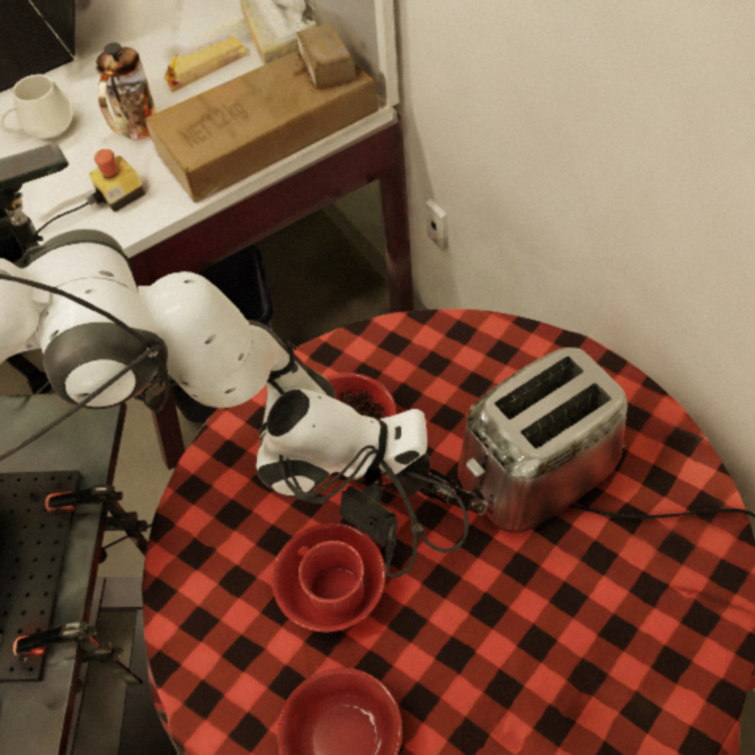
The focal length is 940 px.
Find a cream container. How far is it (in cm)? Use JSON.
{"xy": [39, 113], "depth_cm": 193.1}
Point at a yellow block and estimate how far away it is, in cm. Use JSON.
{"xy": [222, 50], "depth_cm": 208.6}
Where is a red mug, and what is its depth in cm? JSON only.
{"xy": [338, 593], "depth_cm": 137.3}
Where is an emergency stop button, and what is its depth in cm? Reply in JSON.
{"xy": [112, 171], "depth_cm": 181.0}
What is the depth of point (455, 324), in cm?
164.2
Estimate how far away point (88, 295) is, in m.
0.961
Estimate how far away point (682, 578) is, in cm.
136.0
